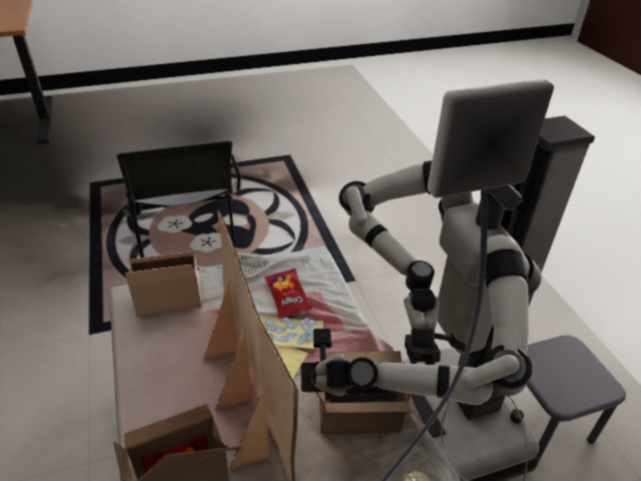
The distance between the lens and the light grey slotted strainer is 2.0 m.
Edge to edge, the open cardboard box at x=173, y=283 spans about 0.2 m.
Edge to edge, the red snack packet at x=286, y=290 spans 0.1 m.
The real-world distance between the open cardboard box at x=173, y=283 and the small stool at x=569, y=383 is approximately 1.3 m.
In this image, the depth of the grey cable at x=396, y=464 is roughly 0.8 m.
